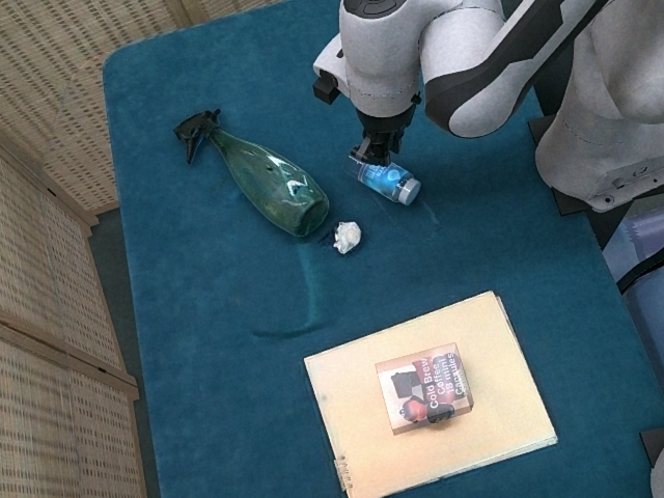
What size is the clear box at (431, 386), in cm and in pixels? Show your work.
Real size ≈ 11.2 cm
Edge pixels: (383, 399), (465, 377)
Size in pixels = √((465 − 383)² + (399 − 377)²) = 85 px
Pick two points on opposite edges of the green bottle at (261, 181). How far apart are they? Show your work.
Real size ≈ 8.4 cm
Edge pixels: (247, 196), (285, 158)
Size in pixels = √((285 − 247)² + (196 − 158)²) = 54 px
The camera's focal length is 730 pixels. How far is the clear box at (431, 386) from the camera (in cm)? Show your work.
Distance = focal length × real size / size in pixels = 730 × 11.2 / 85 = 96.2 cm
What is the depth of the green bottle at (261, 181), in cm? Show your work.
Distance = focal length × real size / size in pixels = 730 × 8.4 / 54 = 113.6 cm
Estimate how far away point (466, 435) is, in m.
0.997
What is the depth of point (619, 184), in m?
1.066
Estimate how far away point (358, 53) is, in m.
0.776
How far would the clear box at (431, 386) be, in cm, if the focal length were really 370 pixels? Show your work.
Distance = focal length × real size / size in pixels = 370 × 11.2 / 85 = 48.8 cm
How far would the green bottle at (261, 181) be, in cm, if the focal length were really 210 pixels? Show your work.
Distance = focal length × real size / size in pixels = 210 × 8.4 / 54 = 32.7 cm
